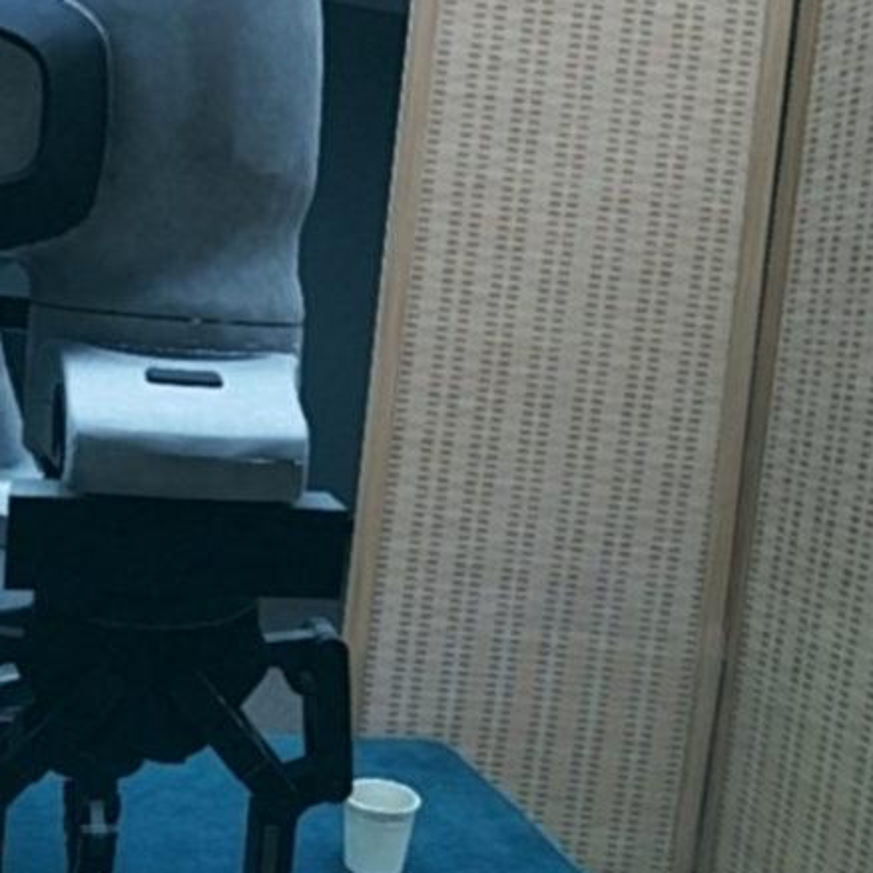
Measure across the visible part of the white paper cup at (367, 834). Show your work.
Physical size ≈ 5.9 cm
Edges: (345, 828), (406, 845)
Apparent size = √((406 − 345)² + (845 − 828)²) = 63 px
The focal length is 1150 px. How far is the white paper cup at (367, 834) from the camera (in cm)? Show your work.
Distance from the camera = focal length × physical size ÷ apparent size = 1150 × 5.9 ÷ 63 = 107.7 cm
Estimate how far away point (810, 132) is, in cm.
138.7
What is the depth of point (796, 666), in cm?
135.2
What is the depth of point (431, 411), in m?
1.446
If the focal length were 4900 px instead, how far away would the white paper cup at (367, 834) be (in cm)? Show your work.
Distance from the camera = focal length × physical size ÷ apparent size = 4900 × 5.9 ÷ 63 = 458.9 cm
